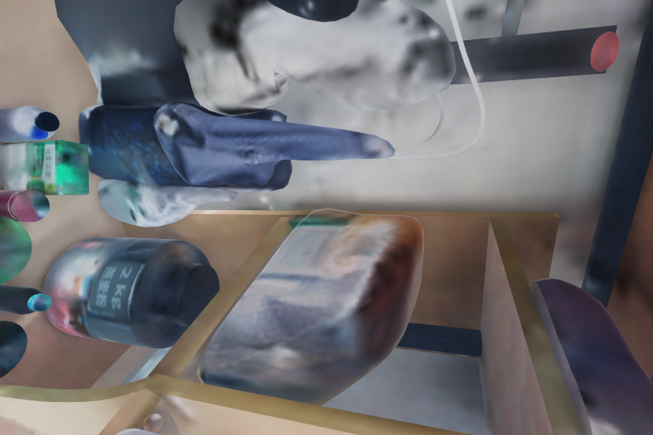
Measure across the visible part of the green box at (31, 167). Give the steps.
Actual size ≈ 15.3 cm
Edge pixels: (0, 167), (88, 167)
Size in pixels = 88 − 0 = 88 px
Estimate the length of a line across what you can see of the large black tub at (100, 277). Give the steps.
Actual size ≈ 19.6 cm
Edge pixels: (116, 342), (132, 237)
Size in pixels = √((132 − 116)² + (342 − 237)²) = 106 px
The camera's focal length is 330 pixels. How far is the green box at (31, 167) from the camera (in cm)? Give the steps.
Depth = focal length × actual size / size in pixels = 330 × 15.3 / 88 = 57.4 cm
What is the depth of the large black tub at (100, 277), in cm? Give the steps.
Depth = focal length × actual size / size in pixels = 330 × 19.6 / 106 = 61.0 cm
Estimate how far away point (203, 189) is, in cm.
63.4
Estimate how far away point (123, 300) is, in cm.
57.4
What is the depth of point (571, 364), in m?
0.28
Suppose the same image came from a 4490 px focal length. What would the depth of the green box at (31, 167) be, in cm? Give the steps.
Depth = focal length × actual size / size in pixels = 4490 × 15.3 / 88 = 780.6 cm
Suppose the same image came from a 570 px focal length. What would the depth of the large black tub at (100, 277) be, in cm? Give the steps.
Depth = focal length × actual size / size in pixels = 570 × 19.6 / 106 = 105.4 cm
